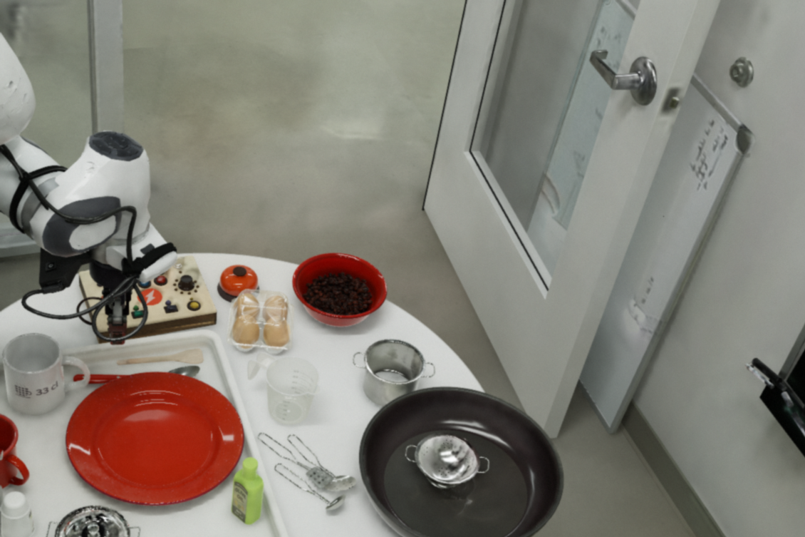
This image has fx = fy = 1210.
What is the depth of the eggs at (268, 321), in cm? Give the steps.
Physical span ≈ 10.6 cm
Edge pixels: (228, 318), (293, 323)
Apparent span = √((293 - 228)² + (323 - 318)²) = 65 px
Depth = focal length · physical span / apparent span = 1210 · 10.6 / 65 = 197.3 cm
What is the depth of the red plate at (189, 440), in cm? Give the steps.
Physical span ≈ 25.8 cm
Edge pixels: (65, 438), (244, 438)
Apparent span = 244 - 65 = 179 px
Depth = focal length · physical span / apparent span = 1210 · 25.8 / 179 = 174.4 cm
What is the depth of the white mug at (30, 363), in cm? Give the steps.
Physical span ≈ 11.9 cm
Edge pixels: (12, 339), (61, 402)
Apparent span = √((61 - 12)² + (402 - 339)²) = 80 px
Depth = focal length · physical span / apparent span = 1210 · 11.9 / 80 = 180.0 cm
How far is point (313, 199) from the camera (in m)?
3.466
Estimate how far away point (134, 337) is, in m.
1.969
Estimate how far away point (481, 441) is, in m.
1.943
